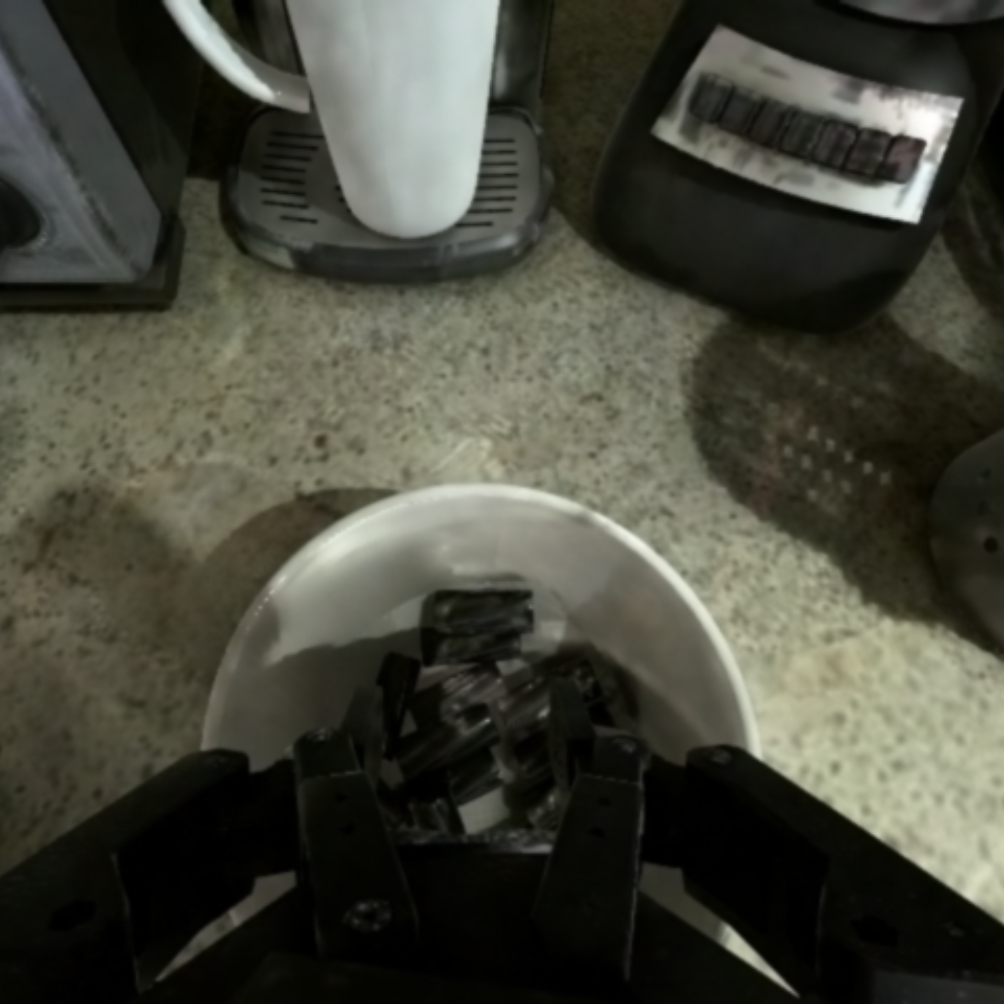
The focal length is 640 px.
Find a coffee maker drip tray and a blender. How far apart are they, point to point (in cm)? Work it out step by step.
Coffee maker drip tray: pixel (314, 189), depth ≈ 32.3 cm
Blender: pixel (827, 126), depth ≈ 24.9 cm
Gap in the image plane ≈ 21.8 cm
Depth gap = 32.3 - 24.9 = 7.4 cm
Total distance = sqrt(gap in the image plane^2 + depth gap^2) = sqrt(21.8^2 + 7.4^2) = 23.0 cm
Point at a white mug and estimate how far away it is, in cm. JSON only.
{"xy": [404, 162], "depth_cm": 26.4}
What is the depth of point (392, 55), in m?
0.220
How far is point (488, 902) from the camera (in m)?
0.088
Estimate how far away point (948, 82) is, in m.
0.247
